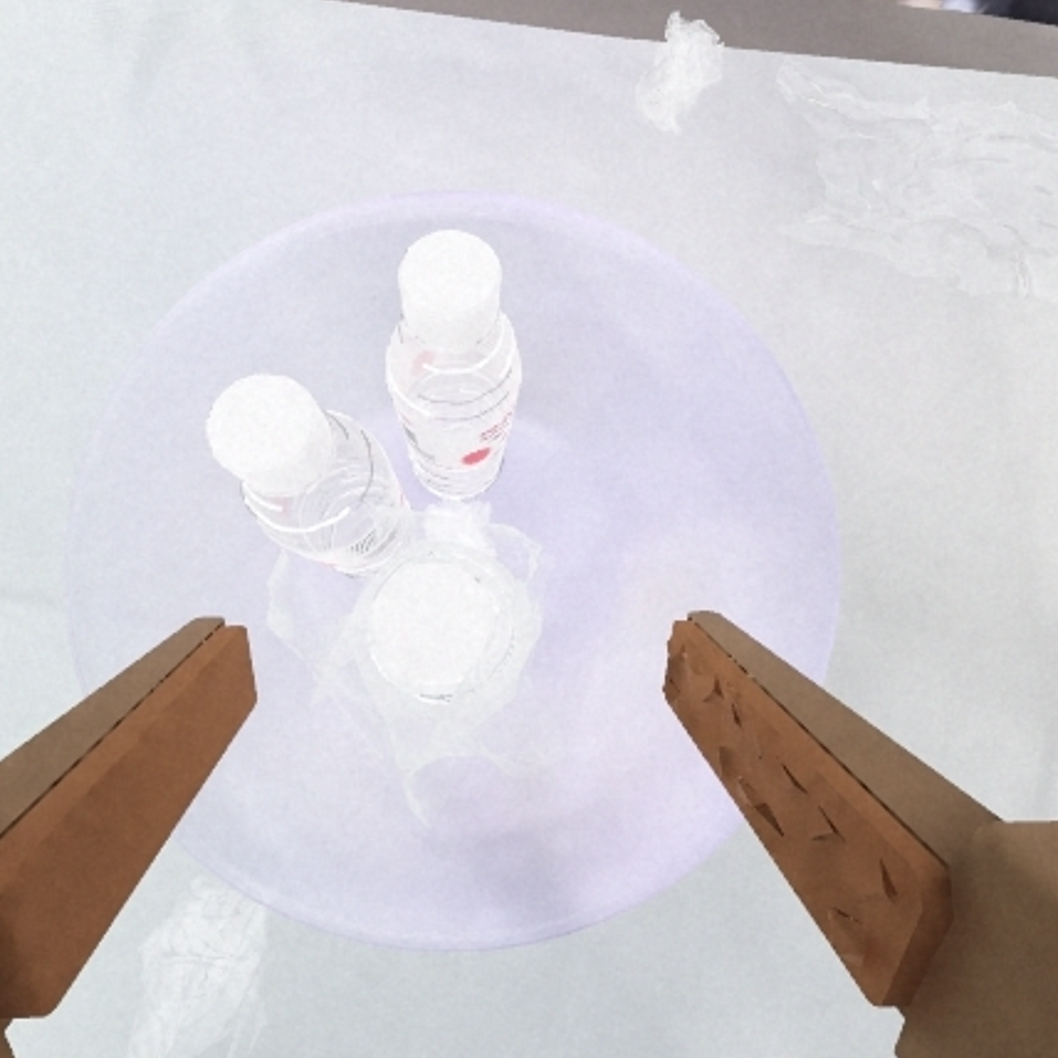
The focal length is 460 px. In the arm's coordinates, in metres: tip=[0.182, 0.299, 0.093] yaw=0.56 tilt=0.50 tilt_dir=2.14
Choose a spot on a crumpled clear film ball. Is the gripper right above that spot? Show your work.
Crumpled clear film ball: at (176, 1019)
Going straight down, the gripper lands at: (461, 646)
Offset right in the image ~ -0.130 m
Offset up in the image ~ -0.164 m
Image right, in the arm's axes = (cos(yaw), sin(yaw)) = (cos(0.56), sin(0.56)) = (0.847, 0.531)
Image up, in the arm's axes = (-sin(yaw), cos(yaw)) = (-0.531, 0.847)
Move = offset right * image right + offset up * image up = -0.130 * (0.847, 0.531) + (-0.164) * (-0.531, 0.847) = (-0.023, -0.208) m
New position = tip + move = (0.182, 0.299) + (-0.023, -0.208) = (0.159, 0.091) m
Length of the move = sqrt((-0.023)**2 + (-0.208)**2) = 0.209 m
Lined up (within 0.02 m)? 0.209 >= 0.02, so no
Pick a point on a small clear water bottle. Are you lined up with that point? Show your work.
Small clear water bottle: at (453, 426)
Going straight down, the gripper lands at: (461, 646)
Offset right in the image ~ -0.003 m
Offset up in the image ~ 0.088 m
Image right, in the arm's axes = (cos(yaw), sin(yaw)) = (cos(0.56), sin(0.56)) = (0.847, 0.531)
Image up, in the arm's axes = (-sin(yaw), cos(yaw)) = (-0.531, 0.847)
Move = offset right * image right + offset up * image up = -0.003 * (0.847, 0.531) + 0.088 * (-0.531, 0.847) = (-0.049, 0.073) m
New position = tip + move = (0.182, 0.299) + (-0.049, 0.073) = (0.133, 0.372) m
Length of the move = sqrt((-0.049)**2 + 0.073**2) = 0.088 m
Lined up (within 0.02 m)? 0.088 >= 0.02, so no
